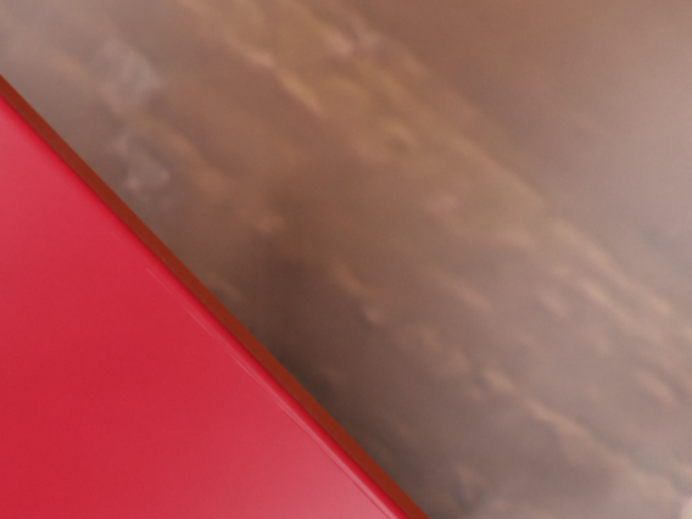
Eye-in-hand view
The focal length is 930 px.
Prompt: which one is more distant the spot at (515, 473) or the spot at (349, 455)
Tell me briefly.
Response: Looks like the spot at (515, 473).

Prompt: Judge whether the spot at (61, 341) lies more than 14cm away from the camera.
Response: no

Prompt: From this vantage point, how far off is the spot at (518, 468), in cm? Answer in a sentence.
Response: It's about 13.3cm away.

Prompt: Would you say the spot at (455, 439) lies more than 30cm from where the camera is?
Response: no

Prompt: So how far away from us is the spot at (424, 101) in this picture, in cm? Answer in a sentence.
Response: It's about 13.0cm away.

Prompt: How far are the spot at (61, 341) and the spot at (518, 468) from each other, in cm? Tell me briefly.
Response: Straight line: 7.5cm.

